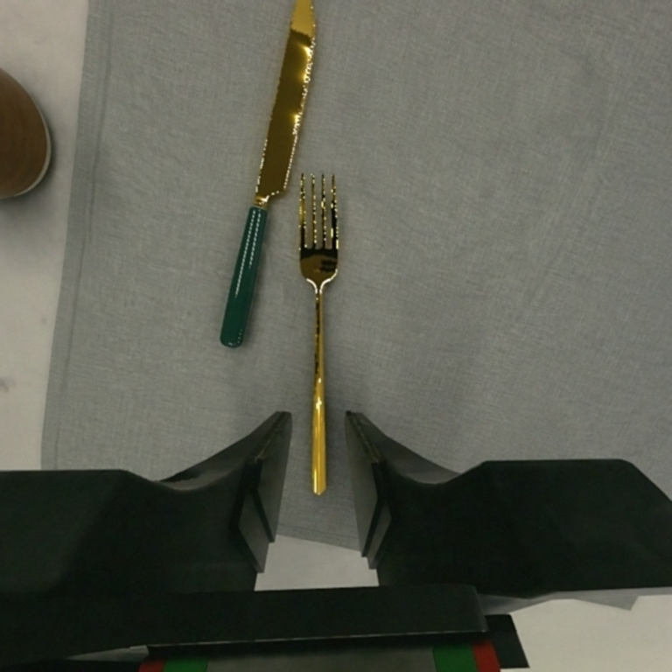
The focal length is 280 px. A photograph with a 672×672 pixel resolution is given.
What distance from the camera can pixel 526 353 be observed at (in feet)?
0.631

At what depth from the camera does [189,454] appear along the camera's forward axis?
0.199 metres

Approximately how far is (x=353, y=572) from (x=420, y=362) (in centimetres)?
18.5

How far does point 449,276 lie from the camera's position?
7.06 inches

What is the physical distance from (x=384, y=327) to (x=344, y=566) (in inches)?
7.87

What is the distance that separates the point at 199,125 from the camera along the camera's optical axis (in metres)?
0.156

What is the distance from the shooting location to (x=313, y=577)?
0.228 meters

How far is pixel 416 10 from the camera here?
14.9cm

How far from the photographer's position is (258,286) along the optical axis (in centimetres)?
17.6

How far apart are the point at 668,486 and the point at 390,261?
289mm

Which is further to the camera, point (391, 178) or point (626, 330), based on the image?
point (626, 330)

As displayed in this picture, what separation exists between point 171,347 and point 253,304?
62 mm

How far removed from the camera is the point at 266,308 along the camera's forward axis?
17.9 cm

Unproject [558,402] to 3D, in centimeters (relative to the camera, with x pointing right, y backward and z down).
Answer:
(16.2, -20.1, 4.8)

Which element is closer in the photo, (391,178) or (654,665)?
(391,178)

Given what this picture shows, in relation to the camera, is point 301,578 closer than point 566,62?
No

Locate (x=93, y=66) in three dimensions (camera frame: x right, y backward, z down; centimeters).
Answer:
(-12.9, -14.8, -14.4)
